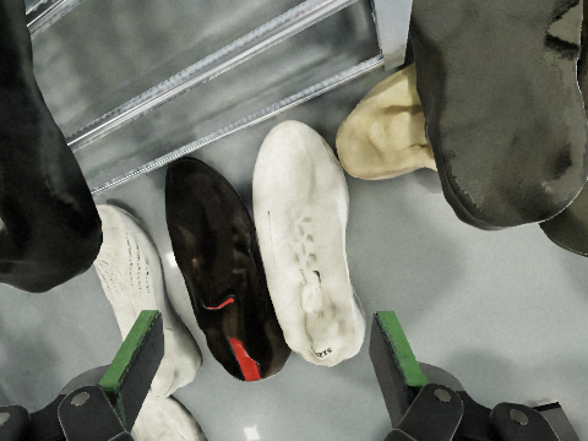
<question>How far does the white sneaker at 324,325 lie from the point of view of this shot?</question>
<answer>347 mm.</answer>
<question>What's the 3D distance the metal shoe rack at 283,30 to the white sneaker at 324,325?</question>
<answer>276 mm.</answer>
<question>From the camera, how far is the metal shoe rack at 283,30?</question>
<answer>148 mm.</answer>
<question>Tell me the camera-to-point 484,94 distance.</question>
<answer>217 mm.</answer>
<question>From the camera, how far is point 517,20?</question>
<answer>219 mm.</answer>
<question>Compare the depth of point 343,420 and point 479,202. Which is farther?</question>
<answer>Point 343,420.</answer>
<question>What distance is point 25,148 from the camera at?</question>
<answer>169 mm.</answer>
